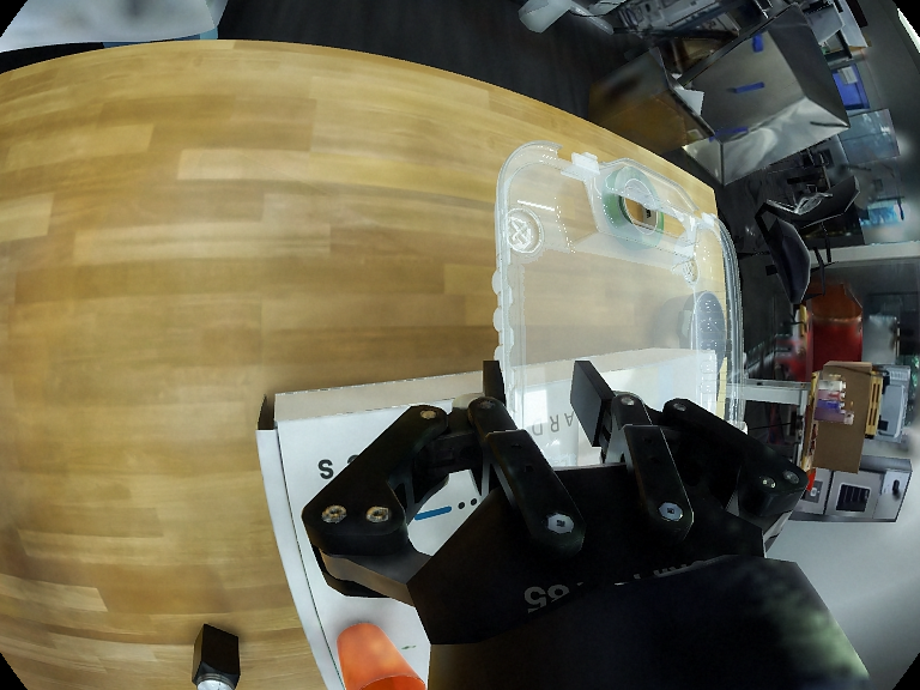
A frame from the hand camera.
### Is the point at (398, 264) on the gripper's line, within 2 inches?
no

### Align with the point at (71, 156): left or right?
left

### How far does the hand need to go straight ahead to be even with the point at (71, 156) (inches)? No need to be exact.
about 2 inches

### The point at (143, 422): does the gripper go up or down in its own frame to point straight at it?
down

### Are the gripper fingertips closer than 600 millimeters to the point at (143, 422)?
yes

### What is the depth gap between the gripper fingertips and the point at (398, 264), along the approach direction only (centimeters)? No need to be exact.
about 15 centimeters

